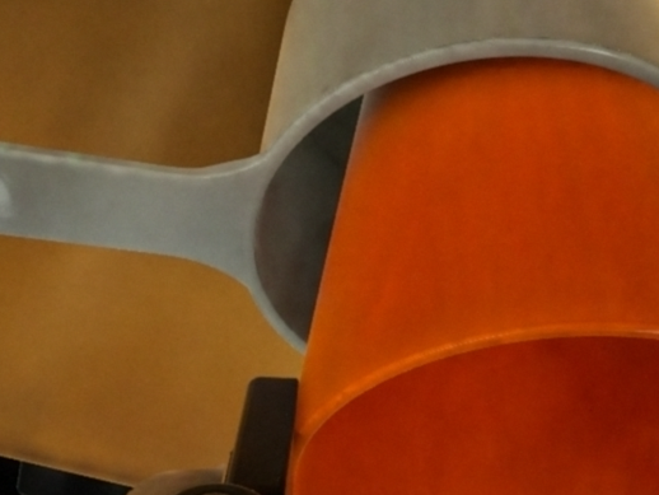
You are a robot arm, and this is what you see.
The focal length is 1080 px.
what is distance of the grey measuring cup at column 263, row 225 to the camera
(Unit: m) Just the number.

0.196

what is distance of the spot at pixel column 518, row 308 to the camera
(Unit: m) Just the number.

0.123

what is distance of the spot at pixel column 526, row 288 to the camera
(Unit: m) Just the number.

0.125

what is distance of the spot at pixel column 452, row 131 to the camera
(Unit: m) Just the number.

0.154

